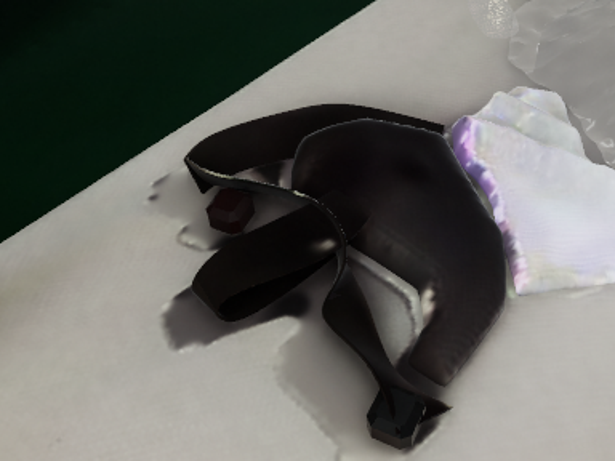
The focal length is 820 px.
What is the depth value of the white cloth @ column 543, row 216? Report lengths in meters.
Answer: About 0.446 m.
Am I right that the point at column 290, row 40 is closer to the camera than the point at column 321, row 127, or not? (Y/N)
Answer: N.
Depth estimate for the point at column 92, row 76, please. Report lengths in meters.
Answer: About 0.607 m.
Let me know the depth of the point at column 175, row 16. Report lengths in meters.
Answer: About 0.648 m.
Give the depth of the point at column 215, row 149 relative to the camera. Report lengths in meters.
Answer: About 0.489 m.
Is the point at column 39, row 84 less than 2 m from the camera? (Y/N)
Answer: Y.
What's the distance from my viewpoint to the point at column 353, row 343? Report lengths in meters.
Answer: About 0.386 m.
